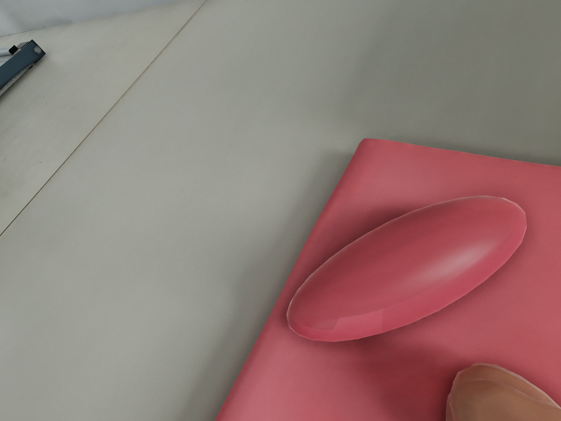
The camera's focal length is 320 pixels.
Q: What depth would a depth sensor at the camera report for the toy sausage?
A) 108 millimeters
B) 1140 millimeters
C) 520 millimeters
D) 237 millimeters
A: A
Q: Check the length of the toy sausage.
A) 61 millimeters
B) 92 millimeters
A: B
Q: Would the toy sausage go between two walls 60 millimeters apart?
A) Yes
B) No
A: A
